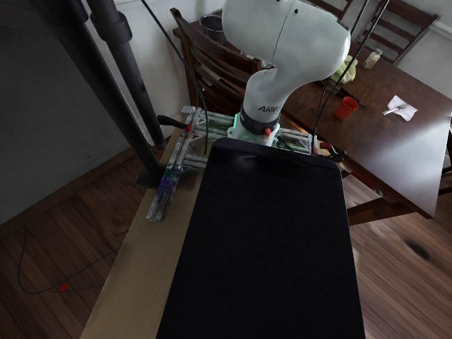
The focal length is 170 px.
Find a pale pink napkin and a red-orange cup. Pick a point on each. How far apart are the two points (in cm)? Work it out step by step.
Pale pink napkin: at (407, 115), depth ≈ 97.6 cm
Red-orange cup: at (343, 109), depth ≈ 80.2 cm
Gap across the image ≈ 45.4 cm
Depth gap = 97.6 - 80.2 = 17.4 cm
Straight-line distance = √(gap across the image² + depth gap²) = √(45.4² + 17.4²) = 48.6 cm
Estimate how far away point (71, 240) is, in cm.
105.4
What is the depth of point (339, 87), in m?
0.96
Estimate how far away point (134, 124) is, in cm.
33.7
